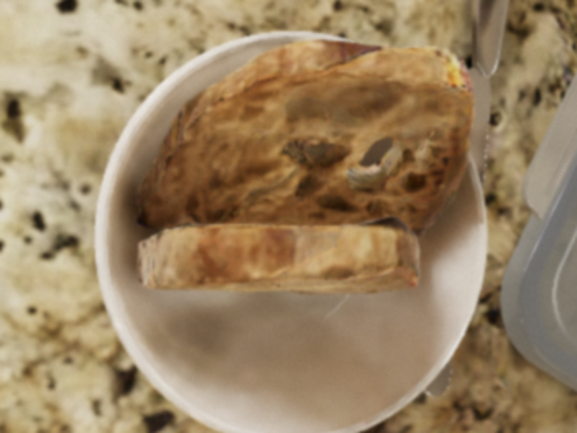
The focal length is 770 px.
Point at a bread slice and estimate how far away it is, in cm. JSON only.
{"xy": [224, 256], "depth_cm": 15.6}
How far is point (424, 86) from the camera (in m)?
0.175
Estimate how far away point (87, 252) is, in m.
0.242
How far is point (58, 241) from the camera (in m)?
0.240
